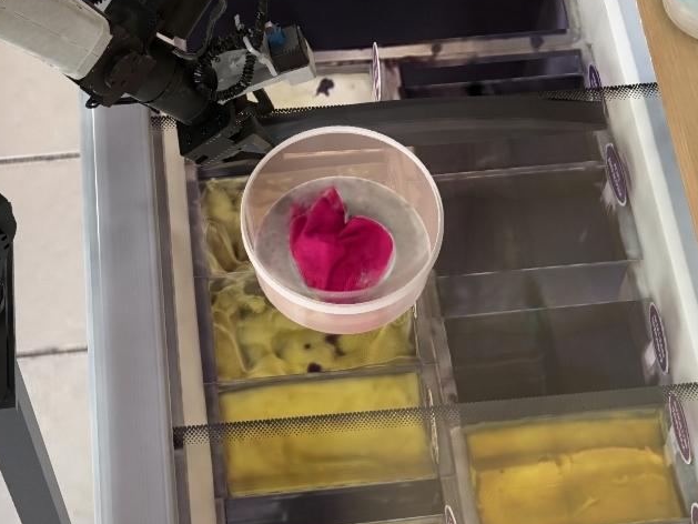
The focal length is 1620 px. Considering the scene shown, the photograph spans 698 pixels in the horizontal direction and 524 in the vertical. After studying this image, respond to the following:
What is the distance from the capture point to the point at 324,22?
2.04m

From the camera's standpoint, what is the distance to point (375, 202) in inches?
59.32

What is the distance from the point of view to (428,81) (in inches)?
86.02

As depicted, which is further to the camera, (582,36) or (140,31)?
(582,36)

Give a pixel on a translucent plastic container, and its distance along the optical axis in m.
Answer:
(351, 158), 1.500 m

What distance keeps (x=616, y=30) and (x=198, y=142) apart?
19.84 inches

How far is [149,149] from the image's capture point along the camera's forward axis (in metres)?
1.53

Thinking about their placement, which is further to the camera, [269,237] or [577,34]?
[577,34]

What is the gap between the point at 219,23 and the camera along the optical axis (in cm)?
201.9

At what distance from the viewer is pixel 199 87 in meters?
1.42

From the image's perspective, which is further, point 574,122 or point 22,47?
point 574,122

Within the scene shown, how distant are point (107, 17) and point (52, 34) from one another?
0.216 feet

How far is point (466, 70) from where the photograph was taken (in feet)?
7.13

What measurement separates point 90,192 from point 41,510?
1.500 feet

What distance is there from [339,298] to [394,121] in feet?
0.60

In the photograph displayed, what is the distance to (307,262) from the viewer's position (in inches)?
57.22

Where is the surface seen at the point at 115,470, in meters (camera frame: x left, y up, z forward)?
(0.196, -0.175, 1.368)

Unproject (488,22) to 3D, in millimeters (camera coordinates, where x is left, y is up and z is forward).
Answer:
(-180, 308, 2086)
